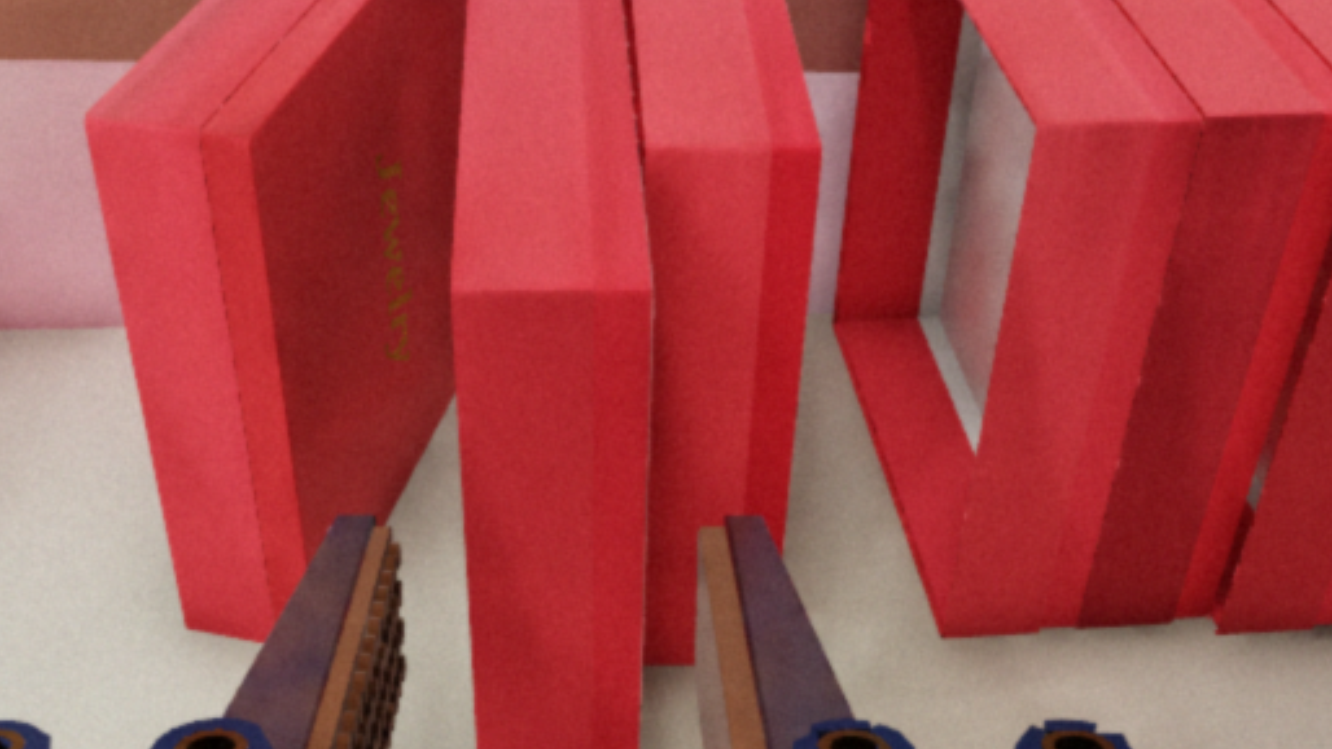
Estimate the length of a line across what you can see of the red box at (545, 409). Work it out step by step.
True span ≈ 2.2 cm
Edges: (456, 409), (650, 409)
Span in pixels = 650 − 456 = 194 px
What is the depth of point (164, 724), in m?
0.26
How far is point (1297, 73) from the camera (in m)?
0.23
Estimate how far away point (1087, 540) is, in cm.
26.5
